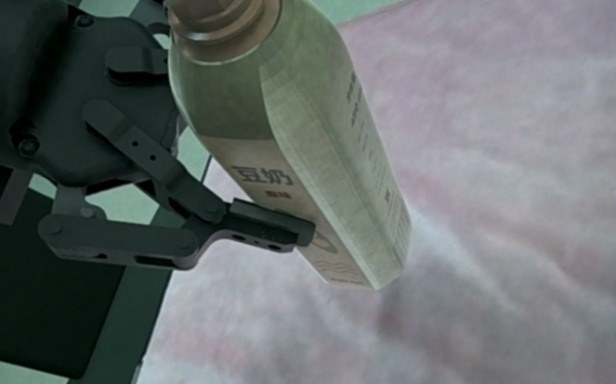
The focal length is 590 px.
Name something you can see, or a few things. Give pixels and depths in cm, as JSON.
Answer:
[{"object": "drink bottle", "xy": [237, 44], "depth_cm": 18.9}]

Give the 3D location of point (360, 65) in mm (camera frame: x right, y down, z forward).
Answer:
(48, -110, 531)

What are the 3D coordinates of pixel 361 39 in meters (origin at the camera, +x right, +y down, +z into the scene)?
(0.051, -0.136, 0.548)

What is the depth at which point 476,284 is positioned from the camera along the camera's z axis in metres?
0.351

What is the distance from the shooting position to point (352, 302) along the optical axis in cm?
40.8

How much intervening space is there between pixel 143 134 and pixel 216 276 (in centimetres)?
28.2

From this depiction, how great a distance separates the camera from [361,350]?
1.258 ft

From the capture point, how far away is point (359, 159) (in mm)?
242

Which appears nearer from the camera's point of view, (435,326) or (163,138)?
(163,138)

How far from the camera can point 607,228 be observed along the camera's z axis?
0.313 m

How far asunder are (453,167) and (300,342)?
0.545 ft

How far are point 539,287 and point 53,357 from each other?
1.017m

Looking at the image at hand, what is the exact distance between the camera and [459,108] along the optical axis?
0.430 m

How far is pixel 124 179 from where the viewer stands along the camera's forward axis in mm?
271

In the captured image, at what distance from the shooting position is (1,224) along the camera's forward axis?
3.543 ft

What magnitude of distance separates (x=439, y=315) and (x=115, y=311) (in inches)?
37.60
